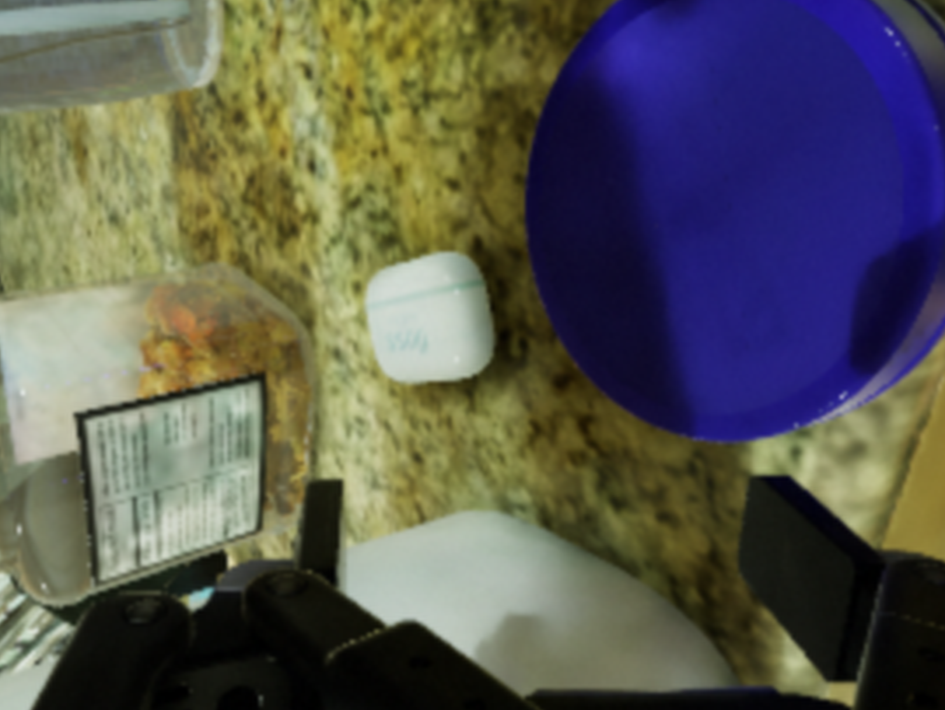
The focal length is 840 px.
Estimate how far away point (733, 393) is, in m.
0.201
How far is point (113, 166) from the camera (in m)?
0.588
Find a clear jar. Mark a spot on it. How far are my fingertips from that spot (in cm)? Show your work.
Where the fingertips would meet: at (536, 501), depth ≈ 17.3 cm
Clear jar: at (180, 442), depth ≈ 37.3 cm
Forward = object depth − fingertip depth = 37.3 − 17.3 = 20.0 cm
Right of the fingertips ≈ -12.2 cm
Down from the fingertips ≈ -0.4 cm
Total distance = √(forward² + right² + down²) = √(20.0² + (-12.2)² + (-0.4)²) = 23.4 cm
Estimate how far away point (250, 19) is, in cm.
38.9
